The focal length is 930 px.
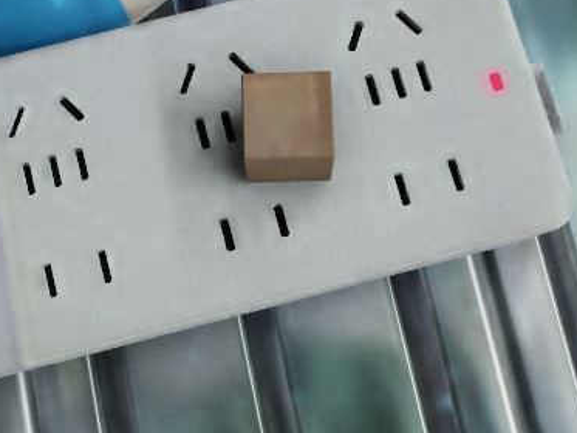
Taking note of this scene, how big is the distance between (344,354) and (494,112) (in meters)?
0.071

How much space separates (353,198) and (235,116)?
0.111ft

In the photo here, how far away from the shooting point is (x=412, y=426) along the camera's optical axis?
0.234 meters

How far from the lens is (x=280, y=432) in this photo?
24.4 centimetres

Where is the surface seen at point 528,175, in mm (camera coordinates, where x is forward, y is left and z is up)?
(217, -56, 10)

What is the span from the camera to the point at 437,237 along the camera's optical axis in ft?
0.702

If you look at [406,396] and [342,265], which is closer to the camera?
[342,265]

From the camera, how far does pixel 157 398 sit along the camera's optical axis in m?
0.236

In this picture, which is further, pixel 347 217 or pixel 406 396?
pixel 406 396

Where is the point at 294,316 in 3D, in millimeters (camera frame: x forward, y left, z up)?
(240, -2, -26)

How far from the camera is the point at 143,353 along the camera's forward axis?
0.238 metres

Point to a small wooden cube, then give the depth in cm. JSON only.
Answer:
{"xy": [280, 141], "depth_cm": 19.9}

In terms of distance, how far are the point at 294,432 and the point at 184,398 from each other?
31 mm

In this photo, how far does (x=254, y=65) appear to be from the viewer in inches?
8.81

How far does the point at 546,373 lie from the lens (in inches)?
9.32

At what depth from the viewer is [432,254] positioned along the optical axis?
0.700 feet

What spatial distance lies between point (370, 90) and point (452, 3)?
0.029 m
